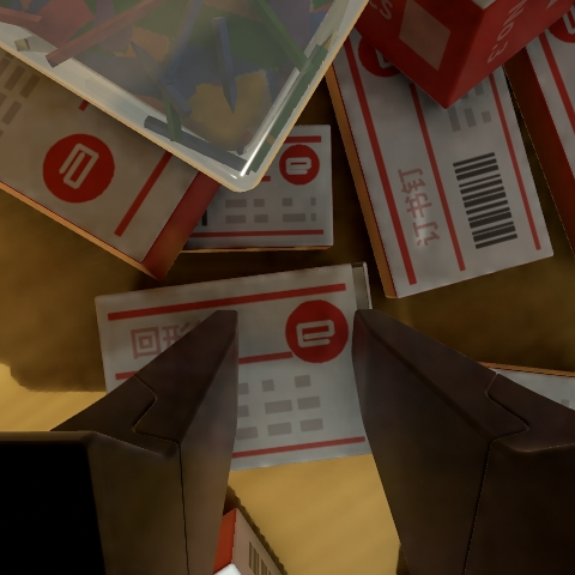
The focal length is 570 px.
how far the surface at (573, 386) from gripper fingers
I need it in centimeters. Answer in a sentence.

Measured from the fingertips, the surface at (573, 386) is 6.8 centimeters away.

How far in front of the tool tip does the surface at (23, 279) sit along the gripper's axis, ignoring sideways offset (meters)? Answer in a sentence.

The axial distance from the jaws to the surface at (23, 279) is 0.034 meters.

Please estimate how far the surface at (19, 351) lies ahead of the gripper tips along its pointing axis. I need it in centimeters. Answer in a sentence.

To be level with the surface at (19, 351), the gripper must still advance 2.7 centimeters.

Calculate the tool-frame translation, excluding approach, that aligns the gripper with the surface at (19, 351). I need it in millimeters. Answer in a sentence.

It's 66 millimeters to the left and 19 millimeters down in the gripper's frame.

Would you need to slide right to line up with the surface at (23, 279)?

No

